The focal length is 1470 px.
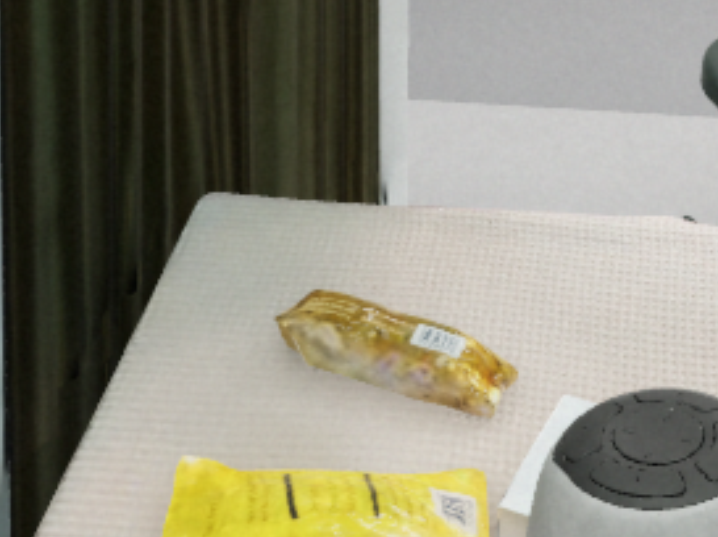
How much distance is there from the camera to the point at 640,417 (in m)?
0.519

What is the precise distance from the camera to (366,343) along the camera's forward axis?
1.131 meters

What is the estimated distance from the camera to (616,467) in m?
0.497

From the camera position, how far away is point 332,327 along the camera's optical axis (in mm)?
1138

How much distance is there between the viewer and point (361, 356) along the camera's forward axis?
113.2 cm

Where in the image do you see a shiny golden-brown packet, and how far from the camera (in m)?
(377, 359), 1.127 m

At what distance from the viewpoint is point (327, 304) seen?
3.791 ft

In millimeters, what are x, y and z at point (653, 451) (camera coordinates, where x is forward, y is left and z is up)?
(502, -101, -63)

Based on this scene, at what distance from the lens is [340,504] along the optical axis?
954 millimetres

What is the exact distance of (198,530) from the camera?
97.3 cm
